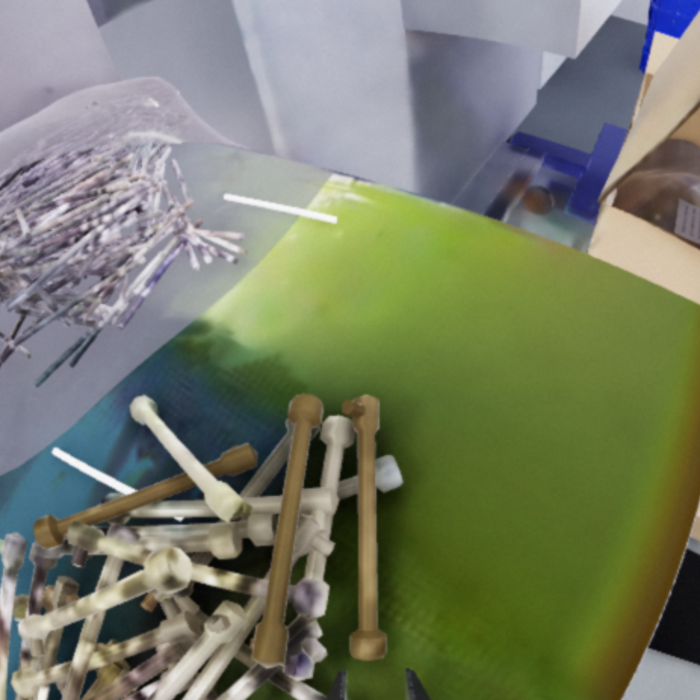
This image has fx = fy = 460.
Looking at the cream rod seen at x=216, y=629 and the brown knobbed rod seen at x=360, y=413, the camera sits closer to the cream rod.
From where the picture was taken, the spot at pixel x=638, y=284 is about 18.1 cm away.
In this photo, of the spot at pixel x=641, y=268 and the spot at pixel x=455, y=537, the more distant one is the spot at pixel x=641, y=268.
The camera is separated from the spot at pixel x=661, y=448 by 13.9 cm.
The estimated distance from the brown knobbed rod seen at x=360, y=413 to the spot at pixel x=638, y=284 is 14.5 cm.
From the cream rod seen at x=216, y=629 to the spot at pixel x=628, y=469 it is 14.2 cm.
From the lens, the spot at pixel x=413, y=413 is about 16.5 cm away.
